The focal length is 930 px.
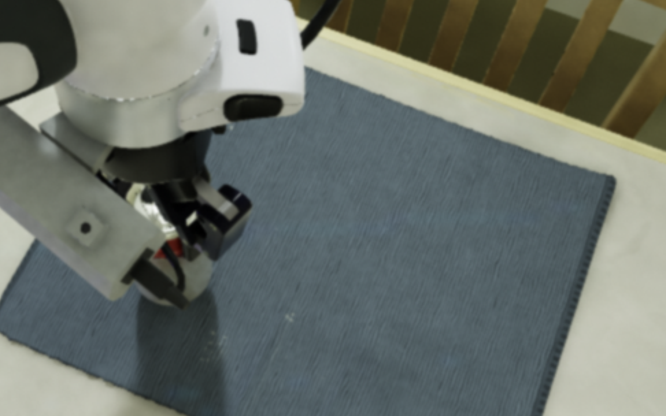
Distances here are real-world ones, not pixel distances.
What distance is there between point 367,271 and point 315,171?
0.334 ft

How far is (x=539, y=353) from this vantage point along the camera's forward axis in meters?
0.748

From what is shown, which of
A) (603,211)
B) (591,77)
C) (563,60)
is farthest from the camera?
(591,77)

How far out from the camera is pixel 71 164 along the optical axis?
46.6 cm

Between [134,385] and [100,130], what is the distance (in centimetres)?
30.5

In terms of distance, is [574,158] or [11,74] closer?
[11,74]

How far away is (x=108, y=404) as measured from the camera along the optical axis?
2.304 feet

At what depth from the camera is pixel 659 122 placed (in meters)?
1.763

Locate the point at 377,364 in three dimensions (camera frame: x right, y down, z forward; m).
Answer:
(0.035, 0.123, 0.727)

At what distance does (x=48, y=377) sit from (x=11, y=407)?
36mm

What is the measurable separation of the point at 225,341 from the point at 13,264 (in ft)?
0.620

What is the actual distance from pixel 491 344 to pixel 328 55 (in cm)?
30.4

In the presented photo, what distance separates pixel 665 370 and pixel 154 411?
0.405 m

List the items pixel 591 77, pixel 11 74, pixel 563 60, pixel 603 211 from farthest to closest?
1. pixel 591 77
2. pixel 563 60
3. pixel 603 211
4. pixel 11 74

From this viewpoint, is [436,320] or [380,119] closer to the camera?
[436,320]

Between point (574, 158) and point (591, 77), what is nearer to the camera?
point (574, 158)

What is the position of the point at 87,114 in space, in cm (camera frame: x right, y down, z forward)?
(-12.2, -4.7, 45.4)

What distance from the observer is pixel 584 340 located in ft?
2.489

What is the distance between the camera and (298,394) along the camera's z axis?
716 millimetres

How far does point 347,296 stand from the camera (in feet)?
2.479

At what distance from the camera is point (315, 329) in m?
0.740

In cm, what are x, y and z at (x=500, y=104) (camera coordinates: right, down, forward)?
(15.0, -9.2, 85.2)

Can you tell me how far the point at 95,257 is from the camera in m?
0.447
